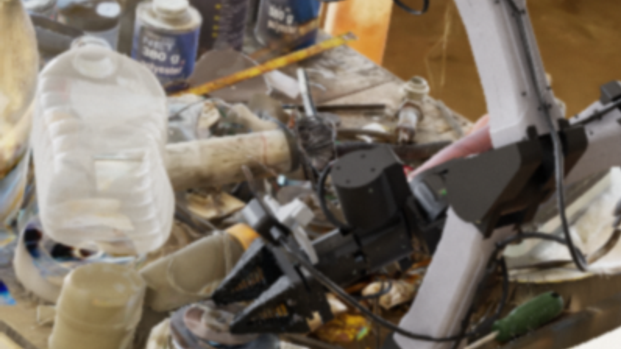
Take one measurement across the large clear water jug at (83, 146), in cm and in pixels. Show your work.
Actual span ≈ 15.1 cm
Opposite edges: (33, 150), (166, 141)
Span in the image = √((166 - 33)² + (150 - 141)²) = 133 px
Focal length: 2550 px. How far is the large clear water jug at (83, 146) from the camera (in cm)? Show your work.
Depth = focal length · actual span / span in the image = 2550 · 15.1 / 133 = 289.5 cm
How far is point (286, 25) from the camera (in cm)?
346.6
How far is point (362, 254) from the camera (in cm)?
262.9
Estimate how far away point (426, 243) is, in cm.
262.9
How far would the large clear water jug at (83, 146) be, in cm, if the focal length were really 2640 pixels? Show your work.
Depth = focal length · actual span / span in the image = 2640 · 15.1 / 133 = 299.7 cm
